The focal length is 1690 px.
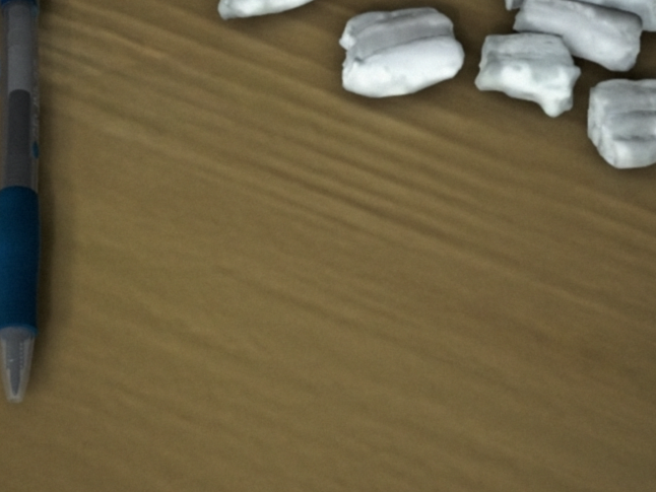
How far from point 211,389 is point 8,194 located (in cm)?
6.9

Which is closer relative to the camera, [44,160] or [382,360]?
[382,360]

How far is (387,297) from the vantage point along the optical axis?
16.13 inches

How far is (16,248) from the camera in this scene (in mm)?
403

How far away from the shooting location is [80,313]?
0.408m

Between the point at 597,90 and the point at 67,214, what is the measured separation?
0.136 m

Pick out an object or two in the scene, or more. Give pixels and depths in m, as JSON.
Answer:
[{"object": "pen", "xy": [14, 357], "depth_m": 0.391}]

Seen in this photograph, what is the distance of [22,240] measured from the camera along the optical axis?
1.327ft

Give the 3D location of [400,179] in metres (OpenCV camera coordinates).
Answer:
(0.018, -0.017, 0.426)

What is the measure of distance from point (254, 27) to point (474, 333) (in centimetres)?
10.6

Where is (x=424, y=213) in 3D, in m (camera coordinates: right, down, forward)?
(0.024, -0.008, 0.421)

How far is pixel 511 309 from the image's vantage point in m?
0.408

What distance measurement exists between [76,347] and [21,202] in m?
0.038

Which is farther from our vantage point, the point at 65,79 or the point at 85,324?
the point at 65,79

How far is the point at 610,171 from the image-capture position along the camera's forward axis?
0.427 m

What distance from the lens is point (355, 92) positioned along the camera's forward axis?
0.436 metres

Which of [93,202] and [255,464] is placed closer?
[255,464]

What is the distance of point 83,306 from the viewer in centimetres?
40.9
